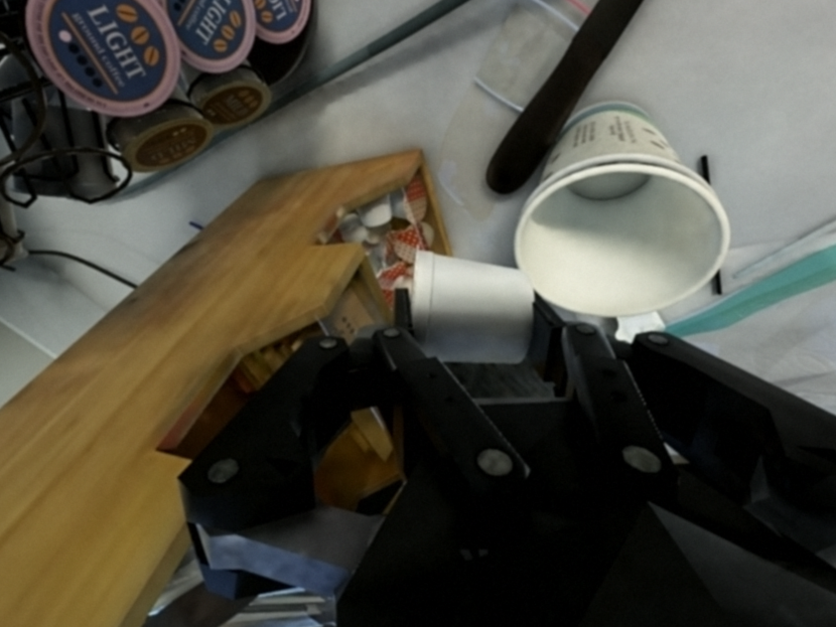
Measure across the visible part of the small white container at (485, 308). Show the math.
True span: about 4.5 cm
Edges: (411, 301), (533, 313)
Span in pixels = sqrt((533 - 411)^2 + (313 - 301)^2) = 123 px
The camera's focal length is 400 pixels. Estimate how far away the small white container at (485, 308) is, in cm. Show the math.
Distance from the camera = focal length * true span / span in pixels = 400 * 4.5 / 123 = 14.6 cm
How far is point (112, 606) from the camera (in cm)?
11.8
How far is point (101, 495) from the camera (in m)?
0.153
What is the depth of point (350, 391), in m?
0.117
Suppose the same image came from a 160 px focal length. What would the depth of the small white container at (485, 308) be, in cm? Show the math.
Distance from the camera = focal length * true span / span in pixels = 160 * 4.5 / 123 = 5.9 cm
